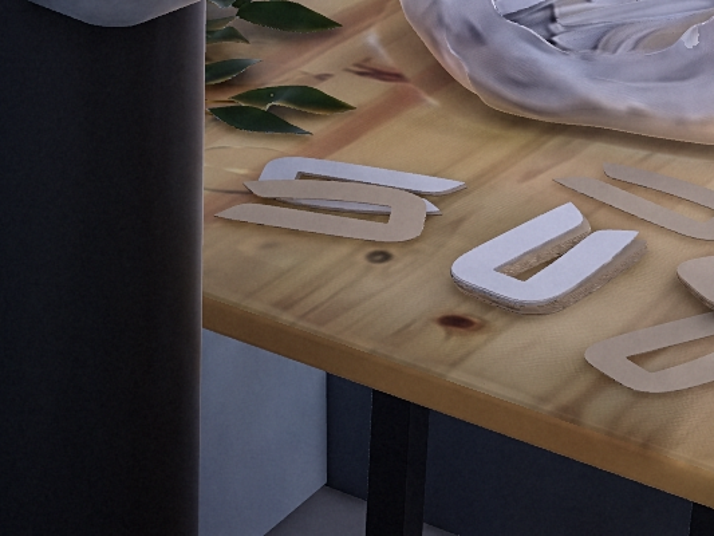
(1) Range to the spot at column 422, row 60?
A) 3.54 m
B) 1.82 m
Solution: B
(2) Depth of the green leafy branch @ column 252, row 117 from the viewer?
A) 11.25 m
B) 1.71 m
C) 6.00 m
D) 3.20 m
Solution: B
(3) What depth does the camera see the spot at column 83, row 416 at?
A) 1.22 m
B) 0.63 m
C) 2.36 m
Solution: A
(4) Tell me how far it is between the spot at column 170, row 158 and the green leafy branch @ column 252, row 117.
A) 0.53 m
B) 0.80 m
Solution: A
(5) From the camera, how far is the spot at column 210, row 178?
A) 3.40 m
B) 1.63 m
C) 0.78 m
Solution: B
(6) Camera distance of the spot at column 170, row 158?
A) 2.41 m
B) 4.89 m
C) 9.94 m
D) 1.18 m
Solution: D
